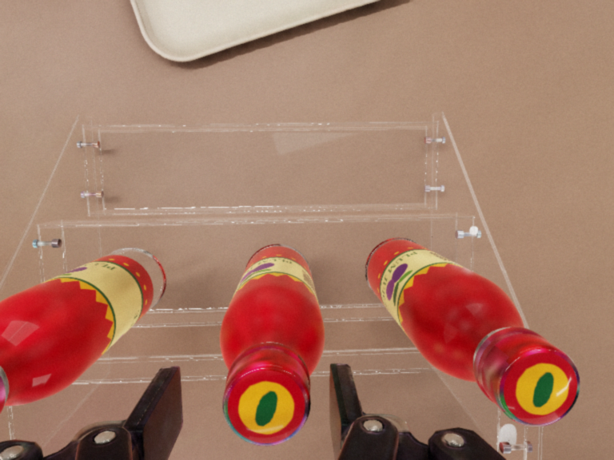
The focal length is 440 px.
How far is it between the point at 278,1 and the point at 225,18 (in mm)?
48

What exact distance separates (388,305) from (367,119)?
19.9 cm

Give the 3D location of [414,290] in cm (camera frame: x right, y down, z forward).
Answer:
(5.2, 2.9, 21.3)

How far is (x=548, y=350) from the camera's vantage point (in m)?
0.140

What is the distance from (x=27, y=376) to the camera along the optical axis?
0.547 ft

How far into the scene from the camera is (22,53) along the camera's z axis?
371 mm

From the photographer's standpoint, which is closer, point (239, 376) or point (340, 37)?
point (239, 376)

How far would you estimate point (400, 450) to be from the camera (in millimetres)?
108

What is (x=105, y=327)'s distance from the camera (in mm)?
212

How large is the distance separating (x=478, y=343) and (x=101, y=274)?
193mm

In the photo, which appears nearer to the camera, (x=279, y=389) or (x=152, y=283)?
(x=279, y=389)

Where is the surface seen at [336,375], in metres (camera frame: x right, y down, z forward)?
(0.010, 0.047, 0.142)

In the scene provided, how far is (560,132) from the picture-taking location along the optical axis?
1.310 feet

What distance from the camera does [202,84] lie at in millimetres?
380

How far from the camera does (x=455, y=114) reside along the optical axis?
0.393 meters

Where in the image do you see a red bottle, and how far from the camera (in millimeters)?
[76,321], 190 millimeters

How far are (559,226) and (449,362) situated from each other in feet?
0.970

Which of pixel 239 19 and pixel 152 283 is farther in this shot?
pixel 239 19
